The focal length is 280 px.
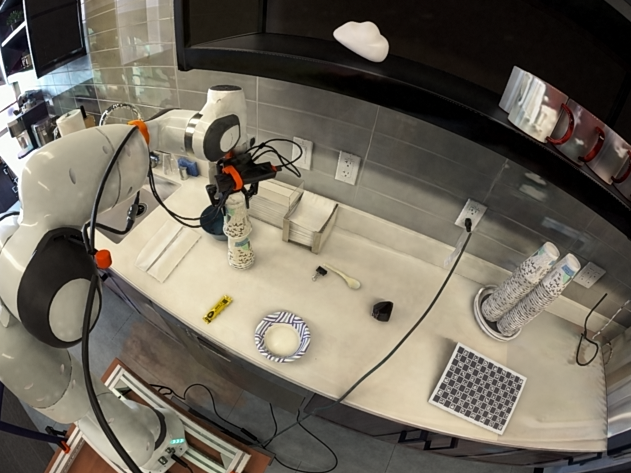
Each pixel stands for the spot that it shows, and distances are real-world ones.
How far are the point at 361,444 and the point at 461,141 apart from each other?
150.6cm

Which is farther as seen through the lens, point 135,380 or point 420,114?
point 135,380

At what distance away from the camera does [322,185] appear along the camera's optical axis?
3.231 ft

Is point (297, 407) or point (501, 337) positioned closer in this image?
point (501, 337)

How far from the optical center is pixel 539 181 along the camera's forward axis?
621 millimetres

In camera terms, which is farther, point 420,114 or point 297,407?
point 297,407

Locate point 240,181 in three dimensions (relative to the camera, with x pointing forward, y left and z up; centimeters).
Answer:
(56.3, 15.9, 11.7)

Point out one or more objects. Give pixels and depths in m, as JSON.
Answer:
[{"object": "purple patterned paper dish", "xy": [273, 337], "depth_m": 0.744}, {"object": "checkered calibration board", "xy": [471, 379], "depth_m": 0.654}, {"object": "napkin holder", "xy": [315, 245], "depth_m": 0.936}, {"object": "cupboard door", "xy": [529, 458], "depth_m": 0.764}, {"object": "coffee cup", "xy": [233, 229], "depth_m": 0.754}]

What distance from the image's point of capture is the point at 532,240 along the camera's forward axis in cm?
74.9

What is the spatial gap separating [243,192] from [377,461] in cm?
150.3

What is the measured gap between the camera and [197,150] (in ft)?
1.510

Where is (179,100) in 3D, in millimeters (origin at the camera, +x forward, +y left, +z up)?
(963, 567, 566)

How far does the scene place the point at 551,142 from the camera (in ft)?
1.014

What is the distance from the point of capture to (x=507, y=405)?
1.951 ft

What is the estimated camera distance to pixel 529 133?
0.327m

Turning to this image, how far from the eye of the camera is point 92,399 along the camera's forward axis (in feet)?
0.455

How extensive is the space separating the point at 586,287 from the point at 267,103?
142.4 centimetres

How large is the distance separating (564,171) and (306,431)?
5.045ft
